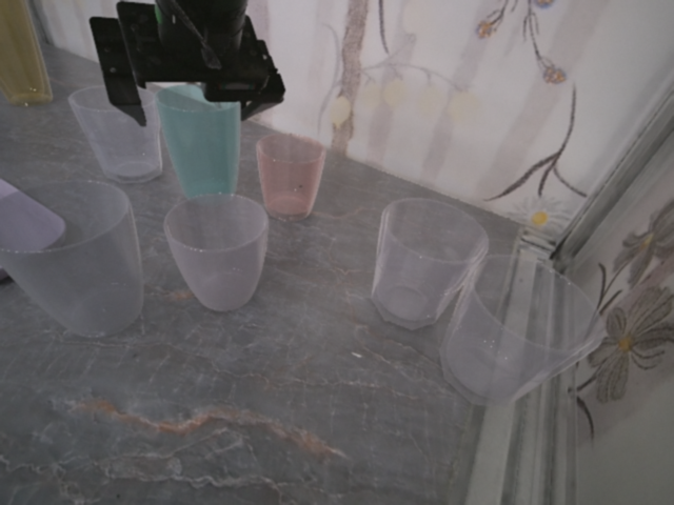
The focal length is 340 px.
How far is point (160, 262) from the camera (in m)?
0.32
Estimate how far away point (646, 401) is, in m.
0.24
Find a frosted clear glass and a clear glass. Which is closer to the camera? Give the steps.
Frosted clear glass: at (76, 266), depth ≈ 20.0 cm
Clear glass: at (484, 359), depth ≈ 22.0 cm
Depths: 20.0 < 22.0
Closer: frosted clear glass
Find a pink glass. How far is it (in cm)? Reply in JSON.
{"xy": [303, 164], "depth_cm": 34.2}
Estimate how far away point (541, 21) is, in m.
0.39
